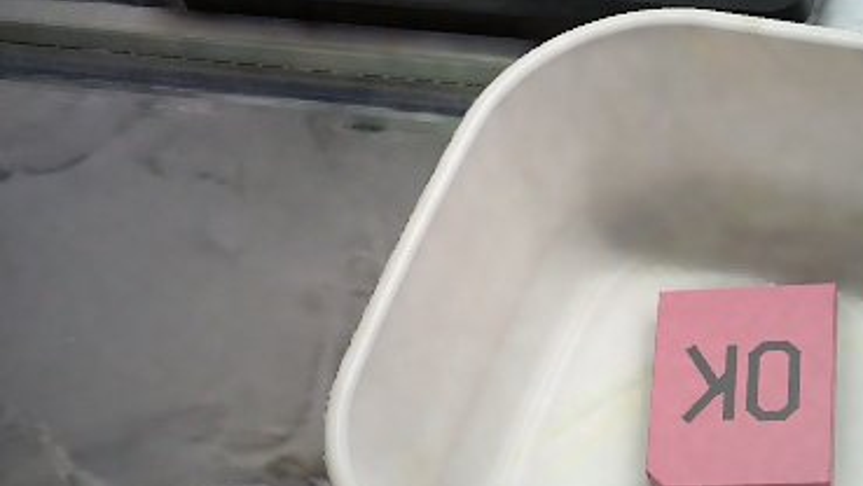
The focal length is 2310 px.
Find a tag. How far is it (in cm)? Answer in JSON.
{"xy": [770, 386], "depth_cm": 55.6}
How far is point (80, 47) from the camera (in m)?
0.699
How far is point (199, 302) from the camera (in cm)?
61.9
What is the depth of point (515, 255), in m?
0.573
